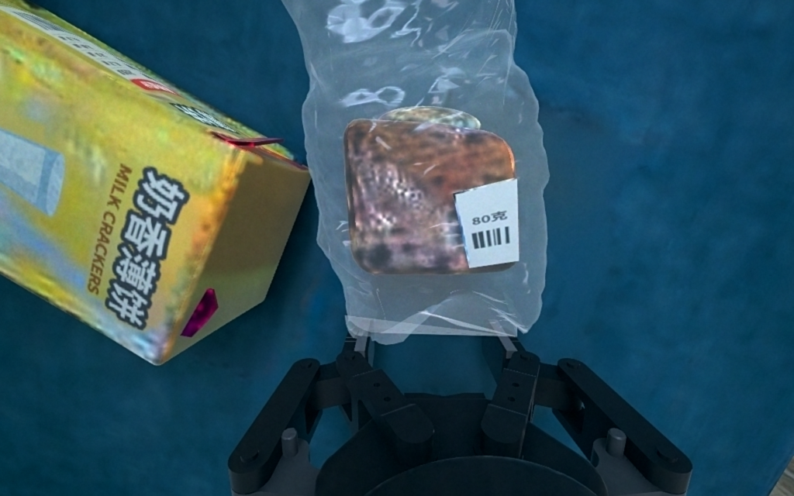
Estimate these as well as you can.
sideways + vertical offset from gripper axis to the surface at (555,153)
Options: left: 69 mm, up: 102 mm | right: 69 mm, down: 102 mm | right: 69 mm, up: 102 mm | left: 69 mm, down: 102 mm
right: 69 mm, up: 102 mm
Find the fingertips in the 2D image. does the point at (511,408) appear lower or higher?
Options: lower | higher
lower
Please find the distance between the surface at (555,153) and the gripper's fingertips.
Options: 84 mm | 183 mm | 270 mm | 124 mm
124 mm
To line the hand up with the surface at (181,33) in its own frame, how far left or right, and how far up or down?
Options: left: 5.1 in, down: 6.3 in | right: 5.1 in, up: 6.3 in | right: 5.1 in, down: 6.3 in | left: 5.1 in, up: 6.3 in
left: 5.1 in, up: 6.3 in
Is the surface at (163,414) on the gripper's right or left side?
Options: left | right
left
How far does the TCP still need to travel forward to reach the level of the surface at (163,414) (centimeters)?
1.3 cm
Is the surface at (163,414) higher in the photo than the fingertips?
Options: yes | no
no
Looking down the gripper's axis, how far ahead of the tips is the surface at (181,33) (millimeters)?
15 mm
